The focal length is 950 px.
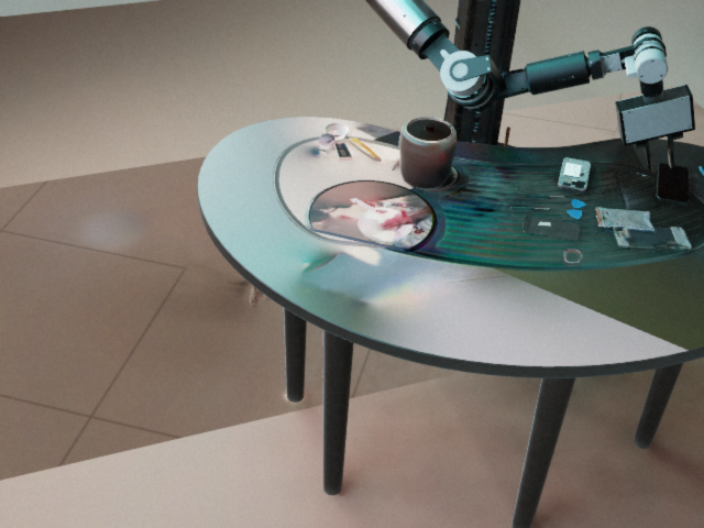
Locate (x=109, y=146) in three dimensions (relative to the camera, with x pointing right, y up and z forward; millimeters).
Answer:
(-837, 404, 3271)

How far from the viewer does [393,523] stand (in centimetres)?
212.3

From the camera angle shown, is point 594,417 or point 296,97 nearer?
point 594,417

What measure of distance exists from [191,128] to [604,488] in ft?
6.344

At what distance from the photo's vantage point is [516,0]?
2.335m

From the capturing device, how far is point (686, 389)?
247.7cm

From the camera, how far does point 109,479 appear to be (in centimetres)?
218.6

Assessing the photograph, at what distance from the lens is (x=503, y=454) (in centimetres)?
228.6

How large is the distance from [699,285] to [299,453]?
3.301 ft

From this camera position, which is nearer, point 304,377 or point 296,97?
point 304,377

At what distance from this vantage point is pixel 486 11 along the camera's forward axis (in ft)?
7.773

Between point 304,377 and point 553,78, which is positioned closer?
point 553,78

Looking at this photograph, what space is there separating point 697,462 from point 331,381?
3.212 ft

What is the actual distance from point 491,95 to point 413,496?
93.6 cm

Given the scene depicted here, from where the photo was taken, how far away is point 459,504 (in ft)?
7.116

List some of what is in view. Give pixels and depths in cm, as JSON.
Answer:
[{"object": "black phone", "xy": [669, 189], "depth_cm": 199.8}, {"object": "clear zip bag", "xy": [606, 220], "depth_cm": 190.7}, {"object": "grey back cover", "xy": [554, 228], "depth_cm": 188.8}, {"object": "dark lidded container", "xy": [415, 157], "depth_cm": 191.9}]

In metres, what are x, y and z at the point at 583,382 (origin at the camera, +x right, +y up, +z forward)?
(0.607, -0.310, 2.485)

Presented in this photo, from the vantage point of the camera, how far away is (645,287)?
1.759 m
